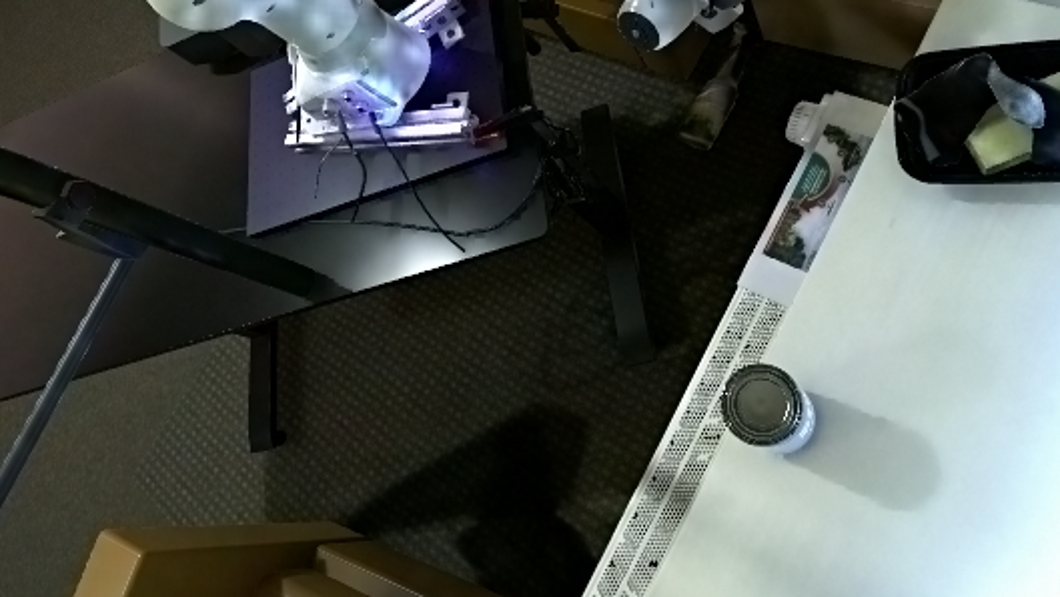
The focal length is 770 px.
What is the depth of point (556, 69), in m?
2.03
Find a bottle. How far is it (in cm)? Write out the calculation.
Position in the image: (716, 95)
Endpoints: (690, 146), (753, 28)
Span in the image = √((753 - 690)² + (146 - 28)²) = 134 px
Physical span ≈ 31.6 cm
Distance from the camera = focal length · physical span / span in the image = 770 · 31.6 / 134 = 181.6 cm
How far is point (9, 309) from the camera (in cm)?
140.3
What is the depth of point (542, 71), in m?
2.04
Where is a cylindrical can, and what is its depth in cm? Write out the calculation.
Position in the image: (750, 415)
Endpoints: (739, 438), (795, 382)
Span in the image = √((795 - 739)² + (438 - 382)²) = 79 px
Physical span ≈ 7.1 cm
Distance from the camera = focal length · physical span / span in the image = 770 · 7.1 / 79 = 69.2 cm
